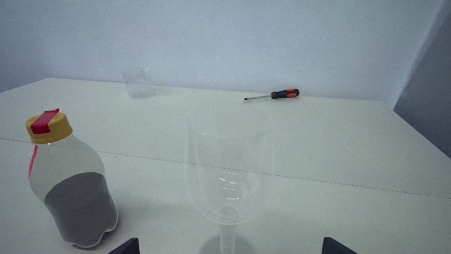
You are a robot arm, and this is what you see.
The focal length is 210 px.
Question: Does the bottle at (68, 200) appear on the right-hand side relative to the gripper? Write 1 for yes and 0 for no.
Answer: 0

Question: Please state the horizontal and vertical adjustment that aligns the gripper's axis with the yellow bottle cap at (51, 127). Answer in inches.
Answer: It's 5.9 inches left and 1.5 inches up.

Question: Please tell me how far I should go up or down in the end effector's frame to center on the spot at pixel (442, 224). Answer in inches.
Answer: Move 4.2 inches down.

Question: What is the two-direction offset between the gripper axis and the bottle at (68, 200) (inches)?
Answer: Go 5.9 inches left and 1.3 inches down.

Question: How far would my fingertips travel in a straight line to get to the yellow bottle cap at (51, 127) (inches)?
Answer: Approximately 7.0 inches.

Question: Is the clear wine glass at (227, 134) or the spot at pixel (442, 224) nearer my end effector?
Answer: The clear wine glass at (227, 134).

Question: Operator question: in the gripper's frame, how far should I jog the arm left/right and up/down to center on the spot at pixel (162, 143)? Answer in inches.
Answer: Go 5.2 inches left and 2.1 inches down.

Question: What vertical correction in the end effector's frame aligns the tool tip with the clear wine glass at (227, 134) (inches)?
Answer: Move 1.3 inches up.

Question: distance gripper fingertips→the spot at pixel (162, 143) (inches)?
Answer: The spot at pixel (162, 143) is 13.9 inches away.

